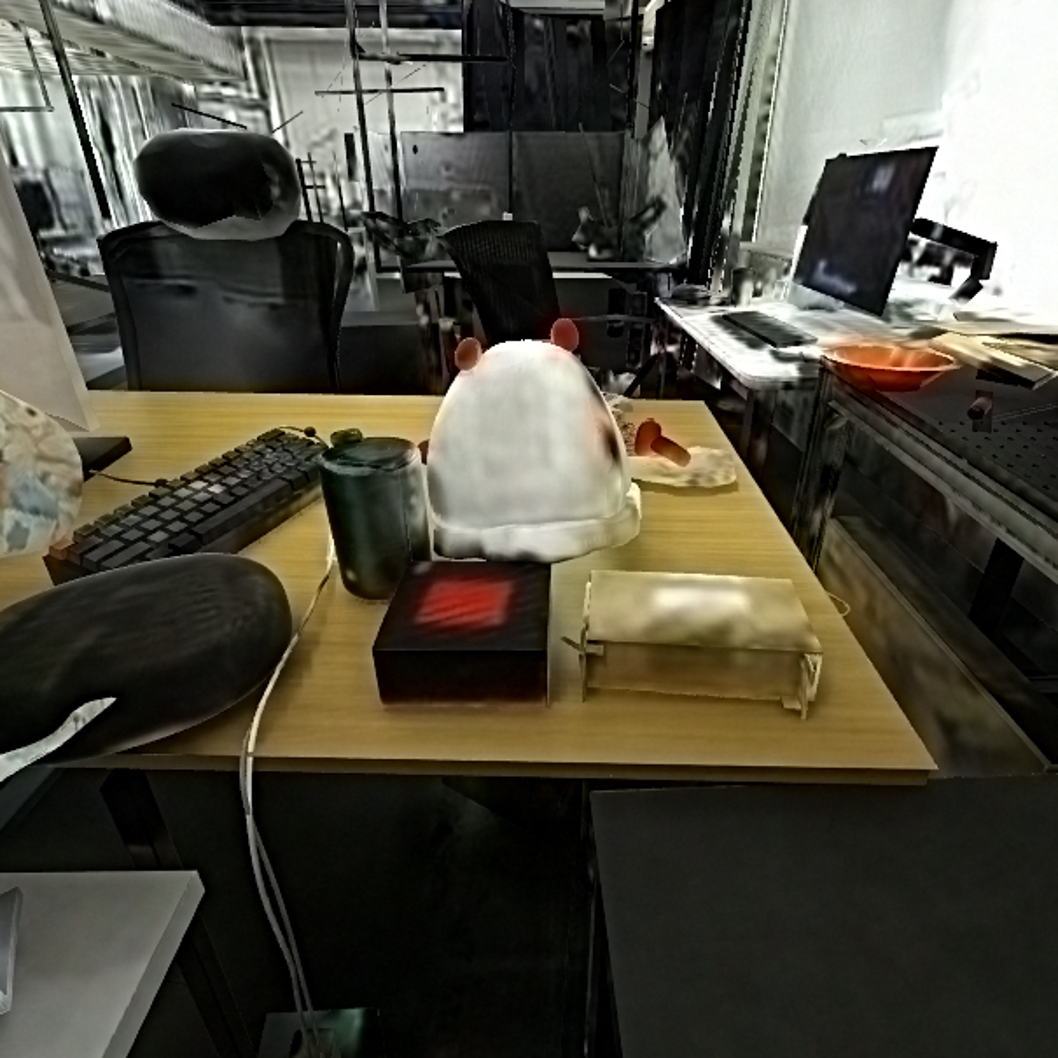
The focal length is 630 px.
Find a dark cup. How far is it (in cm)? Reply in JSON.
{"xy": [362, 480], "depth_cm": 49.1}
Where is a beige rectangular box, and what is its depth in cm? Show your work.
Position in the image: (772, 621)
Opposite edges: (580, 633), (823, 650)
Apparent size = sqrt((823 - 580)^2 + (650 - 633)^2) = 244 px
Actual size: about 16.5 cm
Distance from the camera = focal length * actual size / apparent size = 630 * 16.5 / 244 = 42.6 cm
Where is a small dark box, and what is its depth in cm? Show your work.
Position in the image: (424, 646)
Opposite edges: (377, 632), (550, 635)
Apparent size = sqrt((550 - 377)^2 + (635 - 632)^2) = 173 px
Actual size: about 11.9 cm
Distance from the camera = focal length * actual size / apparent size = 630 * 11.9 / 173 = 43.3 cm
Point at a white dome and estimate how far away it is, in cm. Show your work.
Position in the image: (529, 490)
Opposite edges: (500, 344), (546, 564)
Apparent size = sqrt((546 - 500)^2 + (564 - 344)^2) = 225 px
Actual size: about 18.8 cm
Distance from the camera = focal length * actual size / apparent size = 630 * 18.8 / 225 = 52.6 cm
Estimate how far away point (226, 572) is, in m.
0.469
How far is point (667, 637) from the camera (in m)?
0.439
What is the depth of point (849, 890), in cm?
34.9
